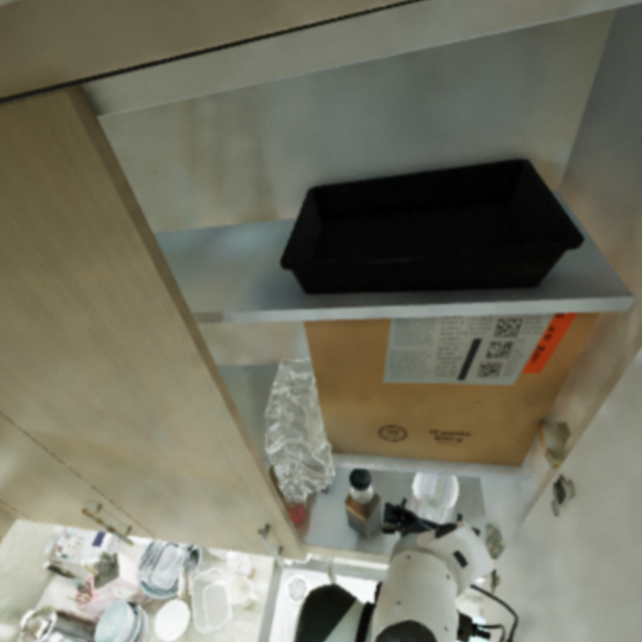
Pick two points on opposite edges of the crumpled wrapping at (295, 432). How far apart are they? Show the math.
Real span ~ 23.2 cm
Endpoints: (279, 364), (309, 493)
Span in pixels = sqrt((309 - 279)**2 + (493 - 364)**2) = 132 px
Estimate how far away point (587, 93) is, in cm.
39.3
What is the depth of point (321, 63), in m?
0.20
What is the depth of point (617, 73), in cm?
34.4
